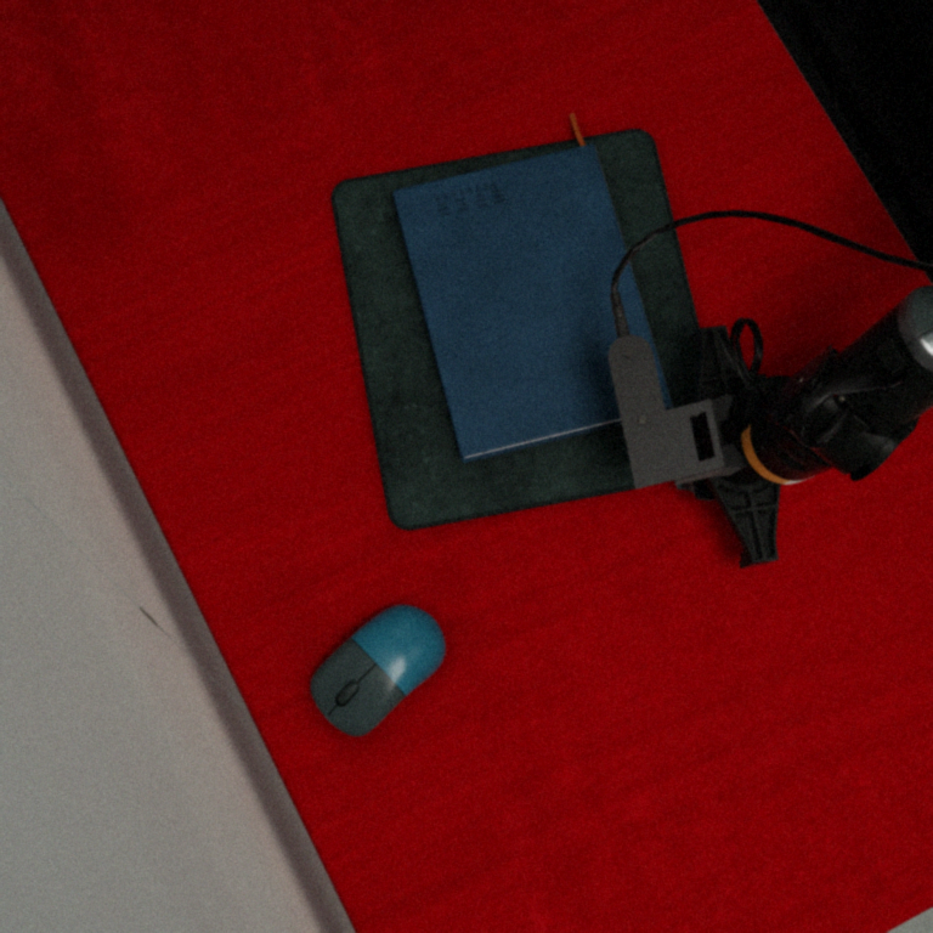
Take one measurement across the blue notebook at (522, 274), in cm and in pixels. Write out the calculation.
Real span ≈ 21.6 cm
Edge pixels: (494, 166), (565, 438)
Span in the image = √((565 − 494)² + (438 − 166)²) = 281 px
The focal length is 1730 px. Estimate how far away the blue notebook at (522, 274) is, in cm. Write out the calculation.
Distance from the camera = focal length × real span / span in the image = 1730 × 21.6 / 281 = 133.0 cm
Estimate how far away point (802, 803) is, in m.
1.186
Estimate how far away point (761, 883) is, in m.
1.172
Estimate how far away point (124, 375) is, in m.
1.270
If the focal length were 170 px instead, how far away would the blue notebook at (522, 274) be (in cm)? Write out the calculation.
Distance from the camera = focal length × real span / span in the image = 170 × 21.6 / 281 = 13.1 cm
